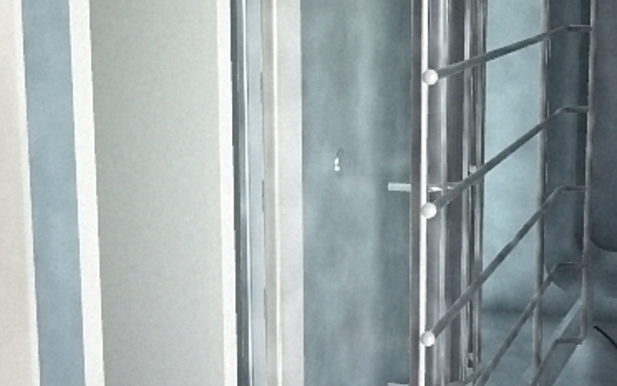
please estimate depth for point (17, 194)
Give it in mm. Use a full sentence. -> Point (17, 194) lies at roughly 101 mm from the camera.
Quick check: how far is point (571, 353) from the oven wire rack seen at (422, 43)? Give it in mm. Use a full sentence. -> Point (571, 353) and the oven wire rack seen at (422, 43) sit about 230 mm from each other.
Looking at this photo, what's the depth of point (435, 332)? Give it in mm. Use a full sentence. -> The distance from the camera to point (435, 332) comes out to 207 mm.
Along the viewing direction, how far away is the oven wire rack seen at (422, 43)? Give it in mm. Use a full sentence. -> In this image, the depth of the oven wire rack seen at (422, 43) is roughly 196 mm.
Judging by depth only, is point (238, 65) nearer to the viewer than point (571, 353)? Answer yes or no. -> Yes.
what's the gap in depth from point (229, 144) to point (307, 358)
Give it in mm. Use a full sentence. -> Seen from the camera, point (307, 358) lies further off than point (229, 144) by about 62 mm.
